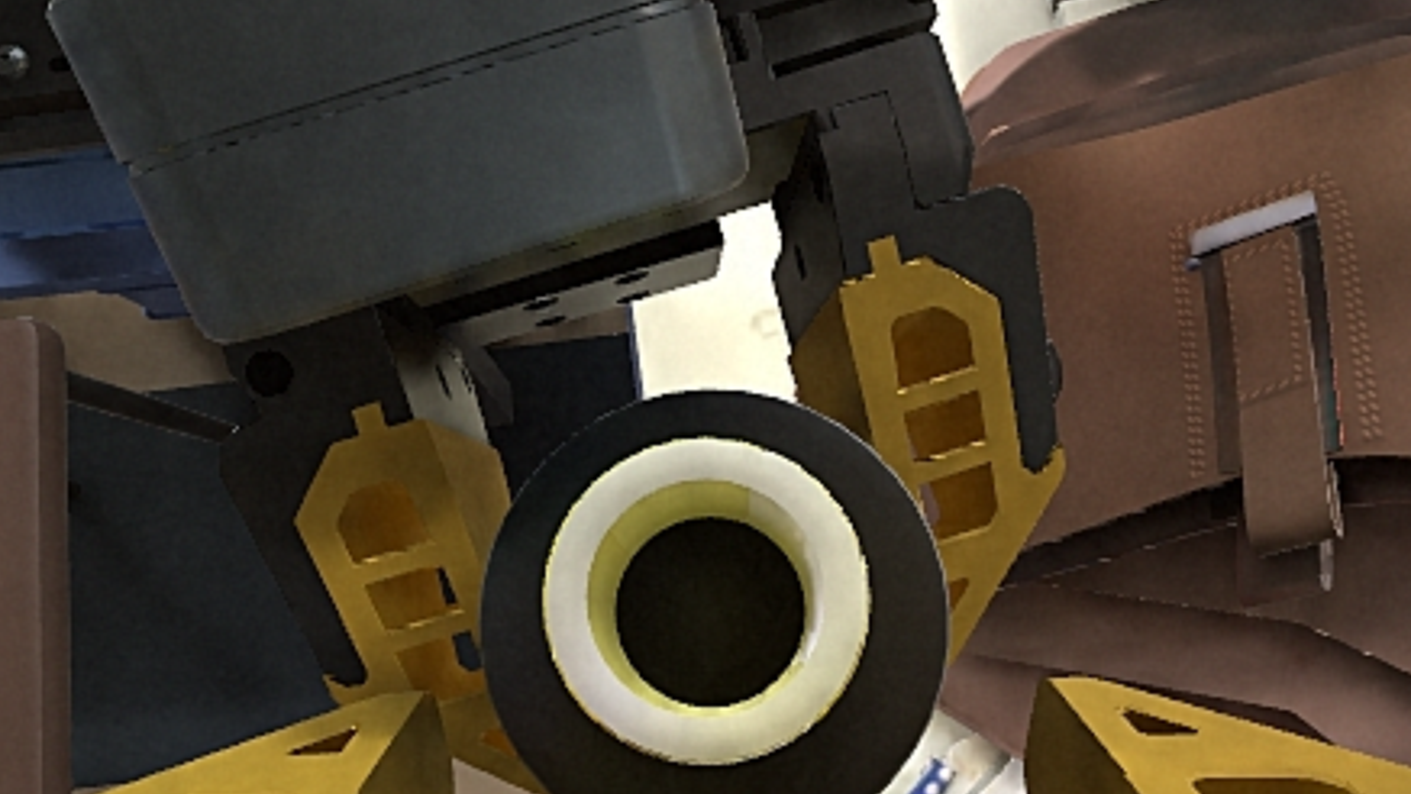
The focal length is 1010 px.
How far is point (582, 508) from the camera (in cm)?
6.2
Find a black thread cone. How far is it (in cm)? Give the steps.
Location: (640, 621)
Edge pixels: (477, 624), (948, 624)
Size in the image = 948 - 477 = 471 px
Physical size: about 3.6 cm
Depth = focal length * physical size / size in the image = 1010 * 3.6 / 471 = 7.7 cm
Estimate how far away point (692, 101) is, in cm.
6.7
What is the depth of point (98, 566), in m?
1.07
